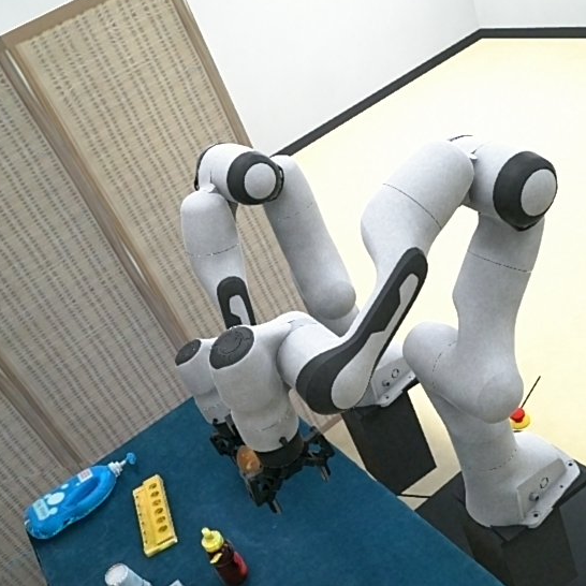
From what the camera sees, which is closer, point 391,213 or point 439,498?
point 391,213

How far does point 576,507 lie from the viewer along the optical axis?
1930 mm

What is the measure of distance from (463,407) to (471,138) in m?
0.417

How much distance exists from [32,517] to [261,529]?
60.9cm

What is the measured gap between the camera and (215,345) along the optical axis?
3.340 feet

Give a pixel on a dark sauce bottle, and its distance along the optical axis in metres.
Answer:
[231,573], 1.457 metres

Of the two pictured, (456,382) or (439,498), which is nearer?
(456,382)

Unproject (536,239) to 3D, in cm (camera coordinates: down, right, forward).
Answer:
(-8.3, 37.8, 115.9)

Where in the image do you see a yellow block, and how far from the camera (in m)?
(152, 537), 1.677 m

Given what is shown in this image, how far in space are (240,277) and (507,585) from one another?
2.628 feet

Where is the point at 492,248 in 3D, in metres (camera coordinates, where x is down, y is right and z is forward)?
(-0.069, 0.310, 1.159)

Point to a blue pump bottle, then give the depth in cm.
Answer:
(81, 500), 180.6 cm

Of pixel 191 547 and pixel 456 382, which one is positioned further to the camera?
pixel 191 547

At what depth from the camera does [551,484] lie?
137.7 centimetres

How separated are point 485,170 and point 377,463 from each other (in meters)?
0.990

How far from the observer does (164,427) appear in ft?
6.657

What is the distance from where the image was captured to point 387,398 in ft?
5.788

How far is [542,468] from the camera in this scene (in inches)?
53.09

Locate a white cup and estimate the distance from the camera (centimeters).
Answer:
[118, 574], 151.7 centimeters

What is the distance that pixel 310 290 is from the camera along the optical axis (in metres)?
1.576

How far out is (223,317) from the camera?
147.4cm
